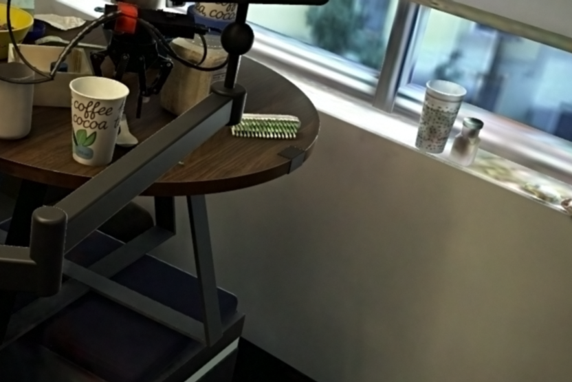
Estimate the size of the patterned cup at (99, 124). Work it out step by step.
True size ≈ 13.5 cm
Edges: (99, 77), (99, 165)
Apparent size = 165 − 77 = 88 px
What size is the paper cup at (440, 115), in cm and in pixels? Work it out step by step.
True size ≈ 16.7 cm
Edges: (434, 153), (447, 81)
Apparent size = √((447 − 434)² + (153 − 81)²) = 73 px
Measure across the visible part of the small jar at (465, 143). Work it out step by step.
True size ≈ 10.7 cm
Edges: (459, 164), (474, 118)
Apparent size = √((474 − 459)² + (164 − 118)²) = 48 px
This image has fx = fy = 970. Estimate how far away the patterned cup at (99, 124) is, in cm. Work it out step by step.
Depth = focal length × true size ÷ apparent size = 970 × 13.5 ÷ 88 = 148.8 cm
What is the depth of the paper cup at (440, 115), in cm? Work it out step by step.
Depth = focal length × true size ÷ apparent size = 970 × 16.7 ÷ 73 = 221.9 cm
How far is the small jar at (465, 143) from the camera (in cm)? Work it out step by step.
Depth = focal length × true size ÷ apparent size = 970 × 10.7 ÷ 48 = 216.2 cm
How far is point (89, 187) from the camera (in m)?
0.715
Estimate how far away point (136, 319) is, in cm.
188.3
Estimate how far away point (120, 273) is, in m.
2.021
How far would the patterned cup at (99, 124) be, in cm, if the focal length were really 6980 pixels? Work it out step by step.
Depth = focal length × true size ÷ apparent size = 6980 × 13.5 ÷ 88 = 1070.8 cm
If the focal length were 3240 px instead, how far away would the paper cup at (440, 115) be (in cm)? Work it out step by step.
Depth = focal length × true size ÷ apparent size = 3240 × 16.7 ÷ 73 = 741.2 cm
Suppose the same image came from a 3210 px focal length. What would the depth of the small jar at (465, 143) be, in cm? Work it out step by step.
Depth = focal length × true size ÷ apparent size = 3210 × 10.7 ÷ 48 = 715.6 cm
